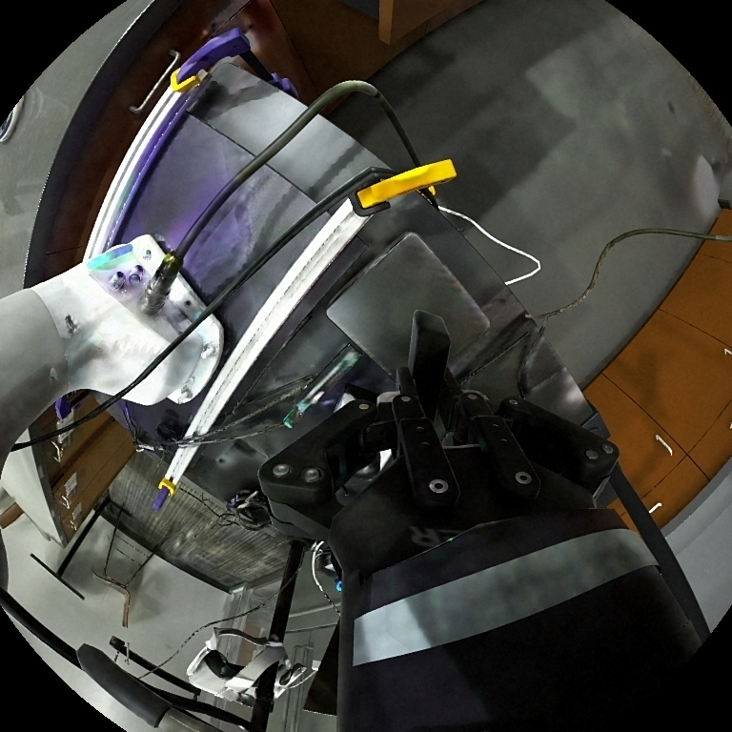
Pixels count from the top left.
1. Does the headset located at 237,678 lie beyond 10 centimetres of the camera? Answer in JSON.
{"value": true}
2. Does the spot at pixel 659,273 lie beyond 200 centimetres of the camera? Answer in JSON.
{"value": false}
3. Does the spot at pixel 495,671 lie beyond 5 centimetres of the camera? Answer in JSON.
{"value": false}
